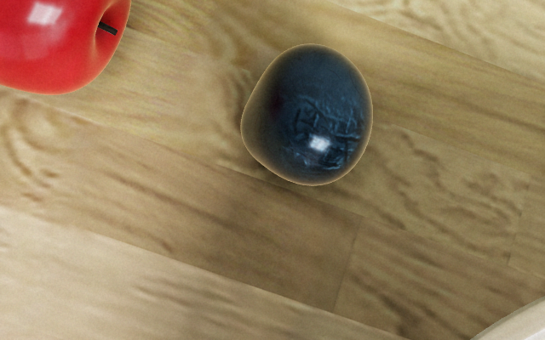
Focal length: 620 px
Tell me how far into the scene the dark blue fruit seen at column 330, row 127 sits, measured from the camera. ~25.0 cm.
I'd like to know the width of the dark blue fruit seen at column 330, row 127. ~5.5 cm.
